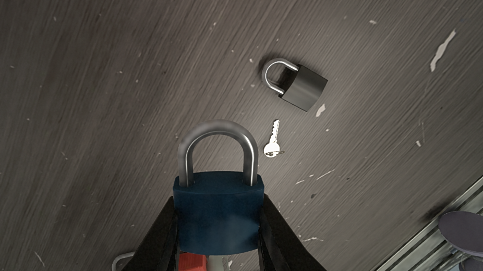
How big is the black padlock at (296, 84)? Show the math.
Real size ≈ 5.3 cm
Edge pixels: (264, 66), (319, 97)
Size in pixels = √((319 − 264)² + (97 − 66)²) = 63 px
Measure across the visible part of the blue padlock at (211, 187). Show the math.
Real size ≈ 3.7 cm
Edge pixels: (172, 187), (264, 187)
Size in pixels = 264 − 172 = 92 px
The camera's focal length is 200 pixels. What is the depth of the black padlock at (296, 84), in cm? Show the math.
Distance = focal length × real size ÷ size in pixels = 200 × 5.3 ÷ 63 = 16.8 cm
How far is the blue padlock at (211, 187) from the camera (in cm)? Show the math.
Distance = focal length × real size ÷ size in pixels = 200 × 3.7 ÷ 92 = 8.0 cm
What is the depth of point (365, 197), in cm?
22.7
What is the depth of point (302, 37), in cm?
16.7
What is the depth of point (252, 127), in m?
0.191
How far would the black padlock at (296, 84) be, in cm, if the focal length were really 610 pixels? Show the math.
Distance = focal length × real size ÷ size in pixels = 610 × 5.3 ÷ 63 = 51.3 cm
